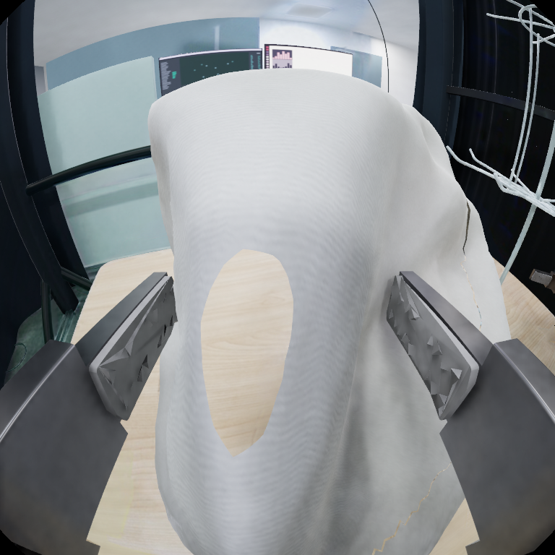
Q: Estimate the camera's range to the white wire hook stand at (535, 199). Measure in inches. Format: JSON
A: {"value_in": 6.1}
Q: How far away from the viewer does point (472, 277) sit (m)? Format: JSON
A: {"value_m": 0.109}
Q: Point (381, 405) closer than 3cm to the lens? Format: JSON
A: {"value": false}
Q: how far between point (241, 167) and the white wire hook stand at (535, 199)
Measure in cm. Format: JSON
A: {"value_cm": 29.8}
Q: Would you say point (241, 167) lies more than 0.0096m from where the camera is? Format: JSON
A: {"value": true}
